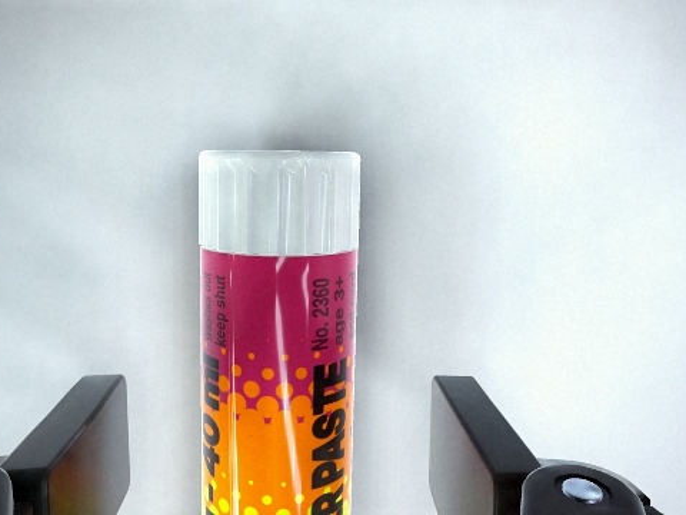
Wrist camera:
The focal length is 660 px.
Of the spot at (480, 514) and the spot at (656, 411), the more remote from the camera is the spot at (656, 411).
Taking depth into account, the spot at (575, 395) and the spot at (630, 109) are 6 cm apart.
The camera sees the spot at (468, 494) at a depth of 9 cm.
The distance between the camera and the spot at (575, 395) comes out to 15 cm.
